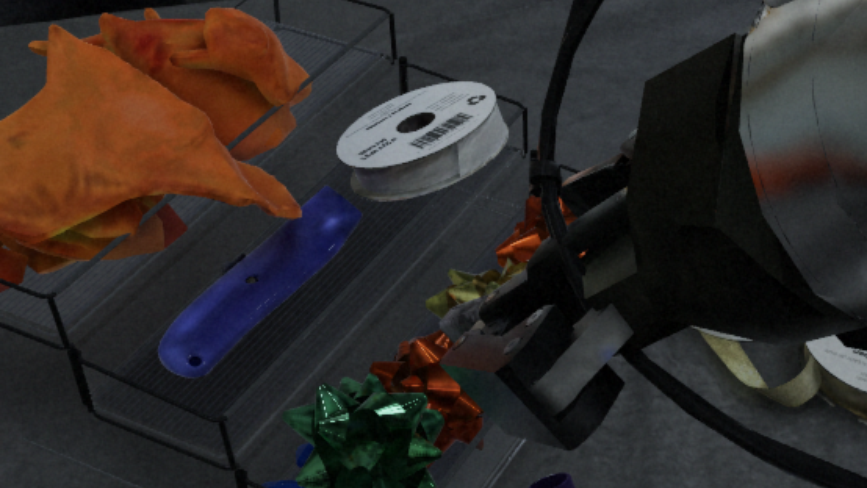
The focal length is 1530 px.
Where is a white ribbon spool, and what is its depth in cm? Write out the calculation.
Location: (448, 133)
Opposite edges: (353, 169), (499, 110)
Apparent span = √((499 - 353)² + (169 - 110)²) = 157 px
Real span ≈ 7.4 cm
Distance = focal length × real span / apparent span = 1530 × 7.4 / 157 = 72.1 cm
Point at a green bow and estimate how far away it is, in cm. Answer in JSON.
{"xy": [381, 441], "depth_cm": 63.3}
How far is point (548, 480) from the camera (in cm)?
46.3
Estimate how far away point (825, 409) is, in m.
0.700
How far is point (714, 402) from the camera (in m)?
0.703
